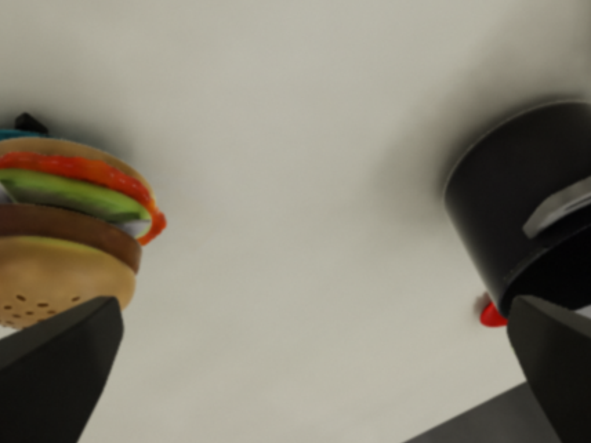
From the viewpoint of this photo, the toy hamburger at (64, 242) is 159 millimetres away.
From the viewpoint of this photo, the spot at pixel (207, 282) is 316 millimetres away.
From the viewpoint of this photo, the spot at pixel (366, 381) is 562 millimetres away.
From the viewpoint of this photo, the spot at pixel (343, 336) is 441 millimetres away.
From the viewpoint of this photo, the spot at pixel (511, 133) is 249 millimetres away.
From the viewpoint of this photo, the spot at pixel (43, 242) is 156 millimetres away.
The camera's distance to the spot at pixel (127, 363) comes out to 378 millimetres.
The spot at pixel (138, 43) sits 178 millimetres from the camera.
